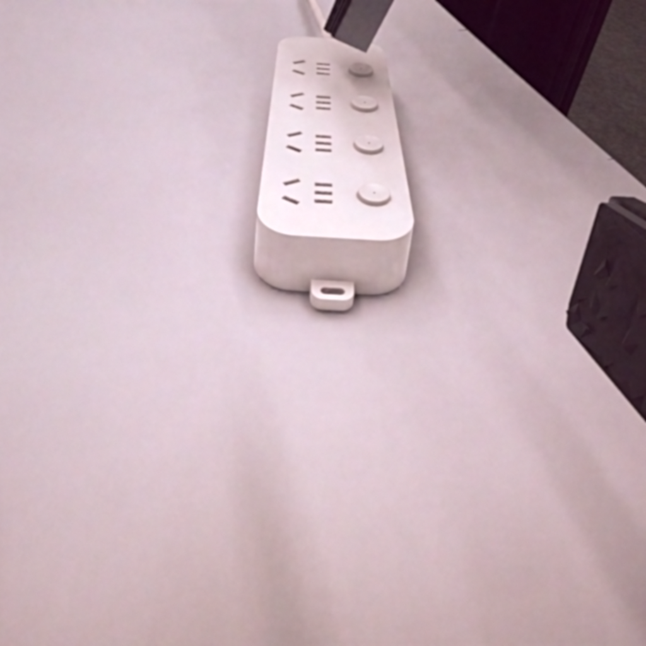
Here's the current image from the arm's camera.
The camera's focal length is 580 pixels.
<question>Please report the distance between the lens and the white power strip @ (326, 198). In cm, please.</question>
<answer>25 centimeters</answer>
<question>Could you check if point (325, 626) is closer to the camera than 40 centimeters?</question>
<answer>Yes</answer>
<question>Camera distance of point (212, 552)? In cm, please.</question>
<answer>18 centimeters</answer>
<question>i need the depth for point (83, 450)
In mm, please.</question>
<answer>198 millimeters</answer>
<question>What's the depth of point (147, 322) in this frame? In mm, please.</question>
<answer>240 millimeters</answer>
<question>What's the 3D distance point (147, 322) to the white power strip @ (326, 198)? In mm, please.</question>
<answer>92 millimeters</answer>
